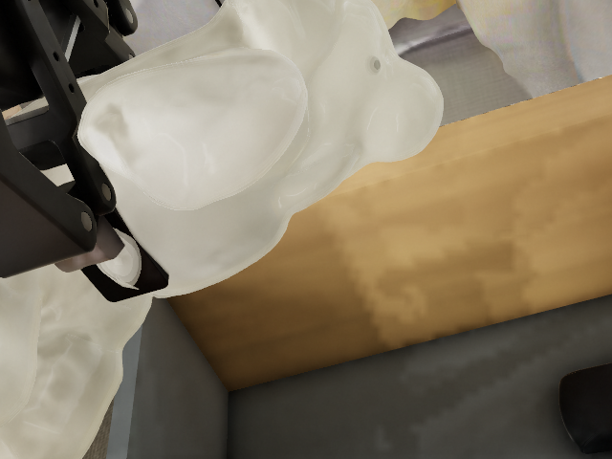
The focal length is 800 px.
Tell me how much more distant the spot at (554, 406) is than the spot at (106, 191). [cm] 26.7
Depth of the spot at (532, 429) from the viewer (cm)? 49.0
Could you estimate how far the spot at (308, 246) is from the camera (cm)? 48.7
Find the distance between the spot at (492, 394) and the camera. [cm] 51.5
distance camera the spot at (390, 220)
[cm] 47.5
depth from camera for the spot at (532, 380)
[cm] 51.2
